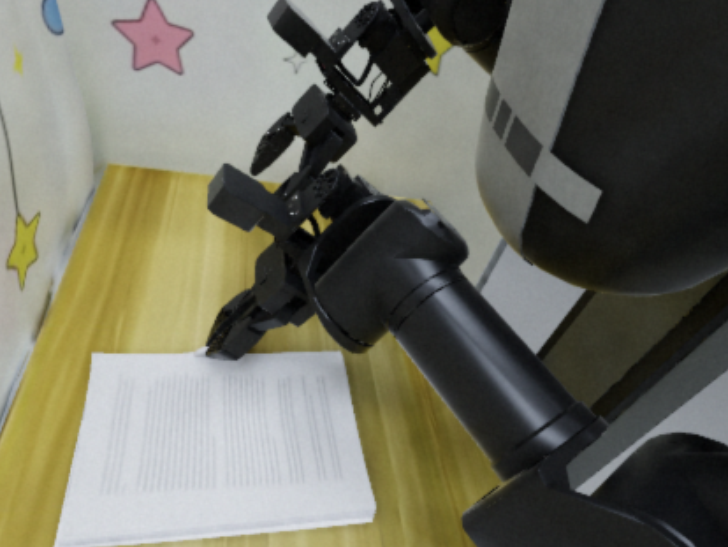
Point column 167, row 280 sits 675 millimetres from the camera.
Point column 283, row 375 appears at a camera distance of 587 millimetres.
As far as I can tell, point column 352, row 466 is 517 millimetres from the camera.
In terms of distance to the camera, between point column 547, row 333 and point column 182, row 364 the larger belongs to point column 547, row 333.
The depth of point column 180, row 403 is 526 millimetres.
Point column 211, row 354 is at a depth of 550 millimetres.
